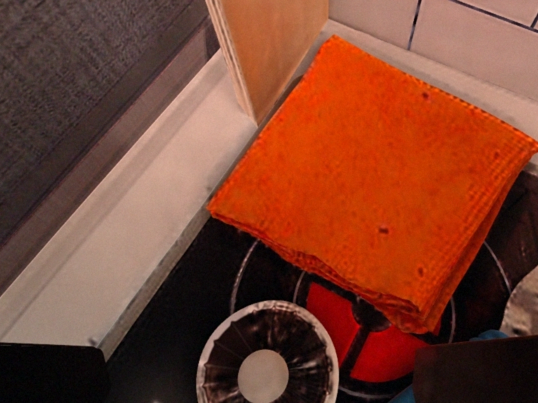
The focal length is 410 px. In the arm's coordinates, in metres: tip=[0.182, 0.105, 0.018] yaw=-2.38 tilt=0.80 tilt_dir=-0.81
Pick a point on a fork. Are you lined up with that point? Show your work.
Fork: pixel (524, 306)
Spot straight below the gripper: (272, 370)
Offset right in the image ≈ 0.089 m
Offset up in the image ≈ 0.023 m
Image right, in the arm's axes = (cos(yaw), sin(yaw)) = (cos(-2.38), sin(-2.38)) = (-0.724, -0.690)
Image up, in the arm's axes = (-sin(yaw), cos(yaw)) = (0.690, -0.724)
Move = offset right * image right + offset up * image up = 0.089 * (-0.724, -0.690) + 0.023 * (0.690, -0.724) = (-0.049, -0.078) m
Target = tip + move = (0.182, 0.105) + (-0.049, -0.078) = (0.133, 0.027) m
Length of the move = sqrt((-0.049)^2 + (-0.078)^2) = 0.092 m
Lined up (within 0.02 m)? 0.092 >= 0.02, so no
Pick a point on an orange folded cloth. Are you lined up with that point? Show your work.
Orange folded cloth: pixel (403, 229)
Spot straight below the gripper: (272, 370)
Offset right in the image ≈ 0.044 m
Offset up in the image ≈ 0.052 m
Image right, in the arm's axes = (cos(yaw), sin(yaw)) = (cos(-2.38), sin(-2.38)) = (-0.724, -0.690)
Image up, in the arm's axes = (-sin(yaw), cos(yaw)) = (0.690, -0.724)
Move = offset right * image right + offset up * image up = 0.044 * (-0.724, -0.690) + 0.052 * (0.690, -0.724) = (0.004, -0.068) m
Target = tip + move = (0.182, 0.105) + (0.004, -0.068) = (0.186, 0.037) m
Length of the move = sqrt(0.004^2 + (-0.068)^2) = 0.068 m
Lined up (within 0.02 m)? 0.068 >= 0.02, so no
